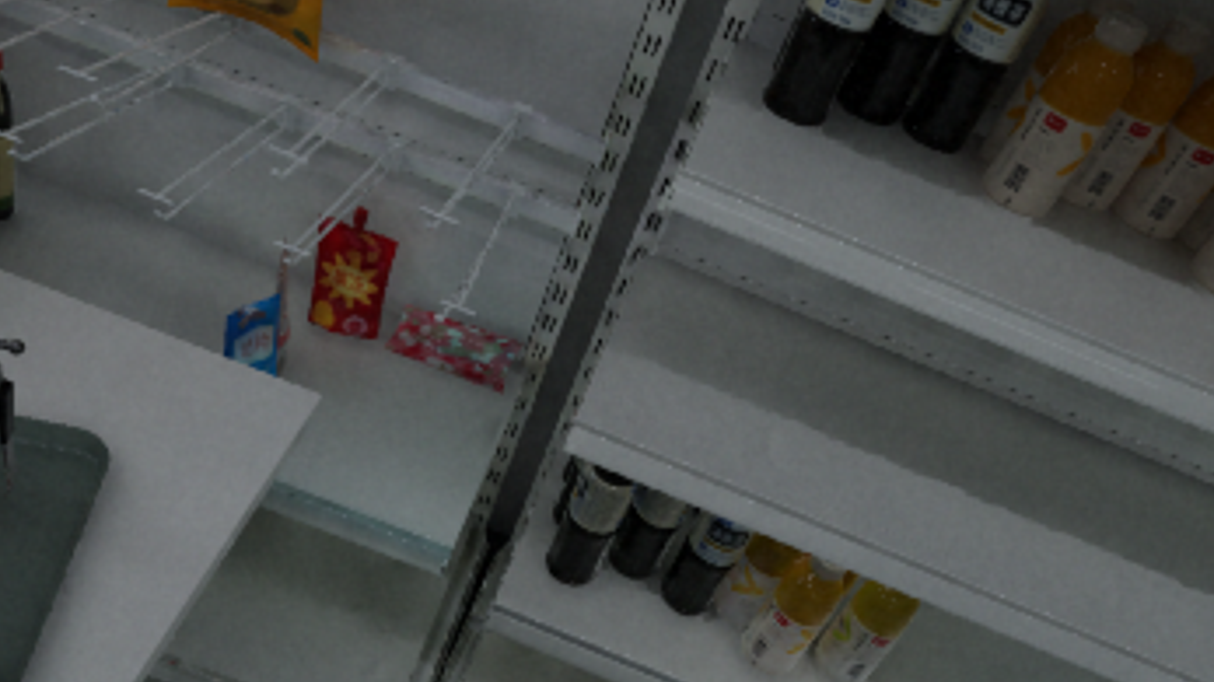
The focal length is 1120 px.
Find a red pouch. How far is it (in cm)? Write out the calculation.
Position in the image: (362, 288)
Edges: (339, 331), (365, 210)
Size in the image = sqrt((365 - 339)**2 + (331 - 210)**2) = 124 px
Physical size ~ 16.5 cm
Distance = focal length * physical size / size in the image = 1120 * 16.5 / 124 = 149.0 cm
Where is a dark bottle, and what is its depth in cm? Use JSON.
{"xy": [582, 557], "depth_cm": 130.6}
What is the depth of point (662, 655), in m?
1.305
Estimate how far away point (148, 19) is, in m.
1.348
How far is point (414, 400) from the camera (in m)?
1.418
